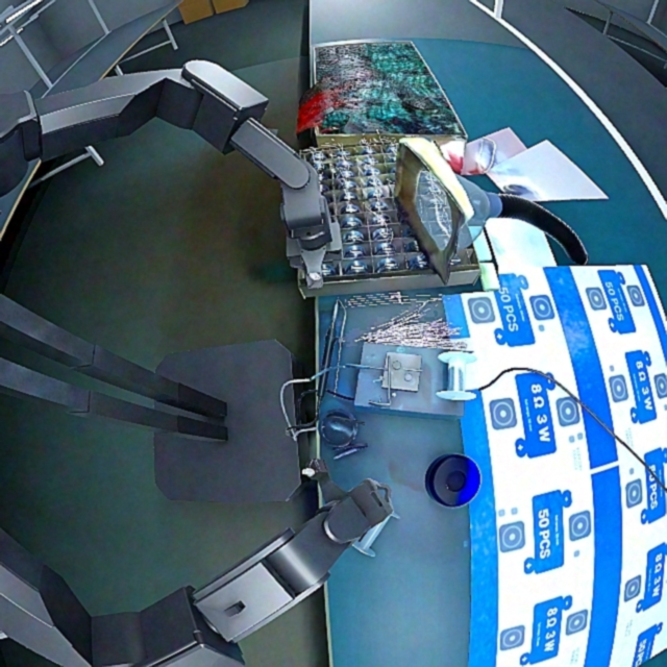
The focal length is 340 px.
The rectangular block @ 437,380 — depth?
590 mm
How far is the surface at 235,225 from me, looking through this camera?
1836 mm
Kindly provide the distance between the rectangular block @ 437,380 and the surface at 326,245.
317 mm
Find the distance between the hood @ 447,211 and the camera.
676 mm
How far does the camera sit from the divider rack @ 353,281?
696 mm
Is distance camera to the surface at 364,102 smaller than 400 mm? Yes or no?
No
